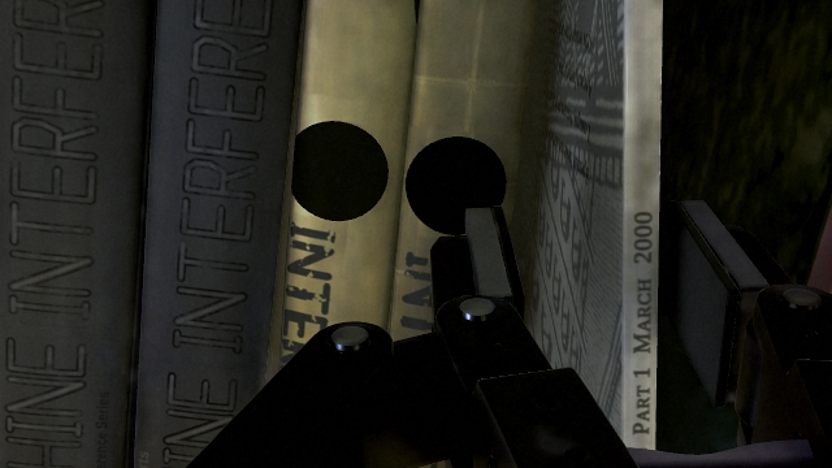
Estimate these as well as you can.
Which of these is nearer to the robot's fingertips: the spot at (364, 139) or the spot at (91, 317)? The spot at (364, 139).
How far the fingers are from the spot at (792, 173)? 5.1 centimeters.
